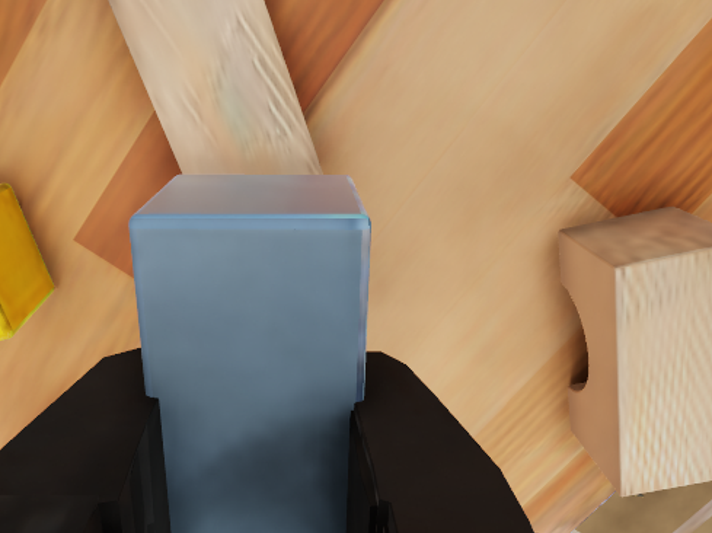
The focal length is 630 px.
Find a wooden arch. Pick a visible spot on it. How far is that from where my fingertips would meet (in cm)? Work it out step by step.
Where the fingertips would meet: at (263, 417), depth: about 10.3 cm
Wooden arch: at (631, 296), depth: about 13.2 cm
Forward = object depth - fingertip depth = 13.2 - 10.3 = 2.9 cm
Right of the fingertips: about 7.6 cm
Down from the fingertips: about -2.0 cm
Straight-line distance = sqrt(forward^2 + right^2 + down^2) = sqrt(2.9^2 + 7.6^2 + (-2.0)^2) = 8.4 cm
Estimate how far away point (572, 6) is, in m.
0.139
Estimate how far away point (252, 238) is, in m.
0.074
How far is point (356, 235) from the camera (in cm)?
7.4
